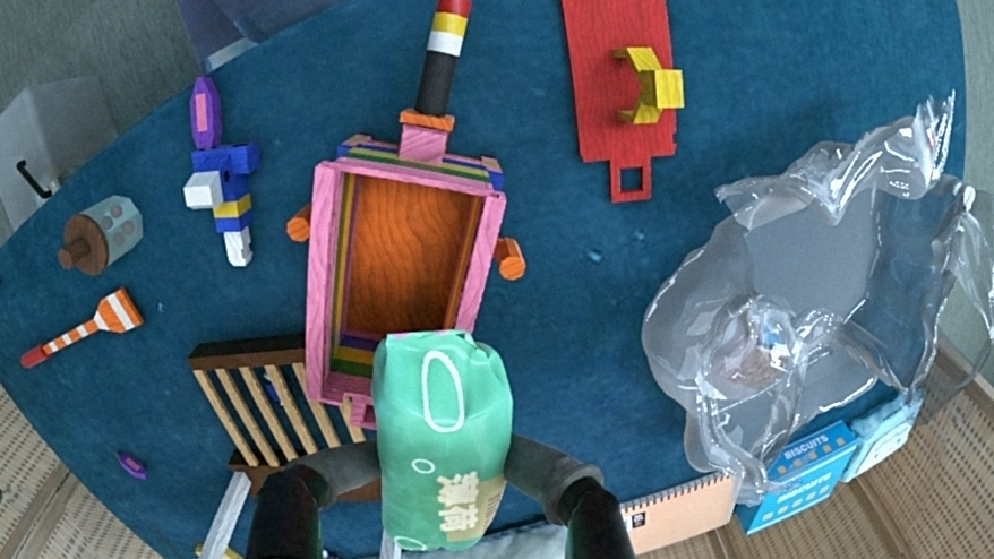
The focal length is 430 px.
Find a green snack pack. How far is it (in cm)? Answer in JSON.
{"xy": [421, 457], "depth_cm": 12.3}
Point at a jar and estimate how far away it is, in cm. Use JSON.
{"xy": [119, 222], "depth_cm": 26.6}
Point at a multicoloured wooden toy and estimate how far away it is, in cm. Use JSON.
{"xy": [419, 242], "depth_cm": 25.7}
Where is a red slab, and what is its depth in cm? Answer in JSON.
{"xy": [611, 104], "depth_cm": 24.6}
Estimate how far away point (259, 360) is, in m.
0.33
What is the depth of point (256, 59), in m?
0.24
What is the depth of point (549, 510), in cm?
11.4
